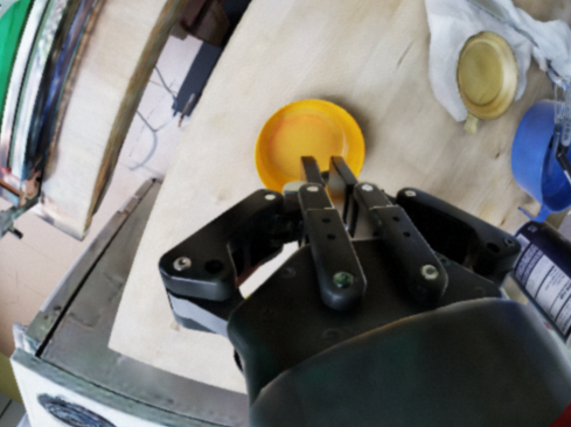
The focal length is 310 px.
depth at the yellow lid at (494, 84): 0.209m
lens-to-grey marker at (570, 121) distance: 0.172m
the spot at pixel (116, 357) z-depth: 0.500m
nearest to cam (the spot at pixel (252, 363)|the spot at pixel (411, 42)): the spot at pixel (252, 363)
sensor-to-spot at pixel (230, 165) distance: 0.228m
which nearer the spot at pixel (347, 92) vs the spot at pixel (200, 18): the spot at pixel (347, 92)
